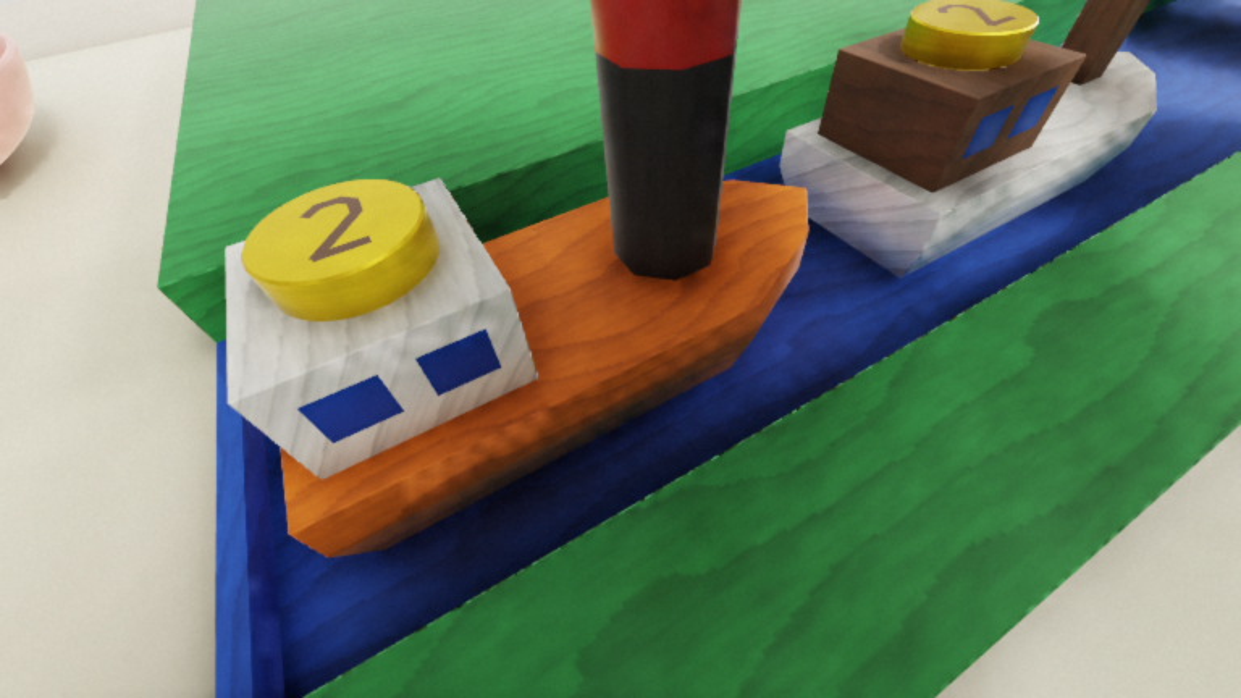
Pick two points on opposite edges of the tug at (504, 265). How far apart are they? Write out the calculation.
Real size ≈ 6.1 cm
Endpoints: (233, 408), (725, 150)
Size in the image = √((725 − 233)² + (408 − 150)²) = 556 px
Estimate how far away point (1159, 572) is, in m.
0.066
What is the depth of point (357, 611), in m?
0.063
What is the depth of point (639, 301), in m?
0.072
